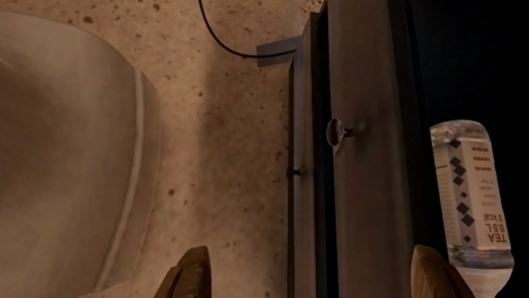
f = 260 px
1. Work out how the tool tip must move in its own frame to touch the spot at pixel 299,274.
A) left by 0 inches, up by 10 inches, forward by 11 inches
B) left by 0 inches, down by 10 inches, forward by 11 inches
B
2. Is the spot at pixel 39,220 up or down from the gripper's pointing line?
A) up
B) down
B
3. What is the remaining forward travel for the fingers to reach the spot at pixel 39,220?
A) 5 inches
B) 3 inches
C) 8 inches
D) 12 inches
A
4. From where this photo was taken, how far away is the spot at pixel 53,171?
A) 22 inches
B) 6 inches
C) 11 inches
C
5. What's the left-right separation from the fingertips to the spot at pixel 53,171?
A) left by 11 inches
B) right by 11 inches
A
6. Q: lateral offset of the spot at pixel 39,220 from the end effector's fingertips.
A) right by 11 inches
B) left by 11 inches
B
